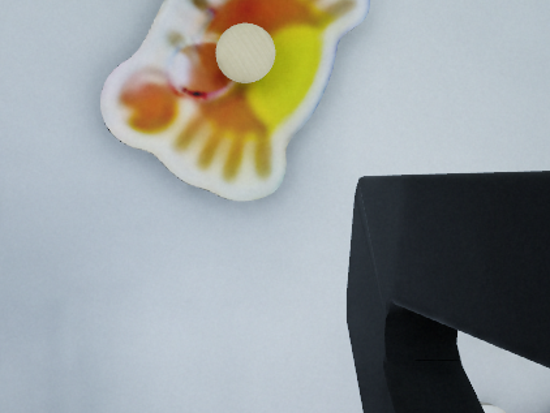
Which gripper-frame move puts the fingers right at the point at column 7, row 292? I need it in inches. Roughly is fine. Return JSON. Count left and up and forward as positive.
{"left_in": 1, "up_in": -2, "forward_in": 4}

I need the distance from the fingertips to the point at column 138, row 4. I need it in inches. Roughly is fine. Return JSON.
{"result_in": 5}

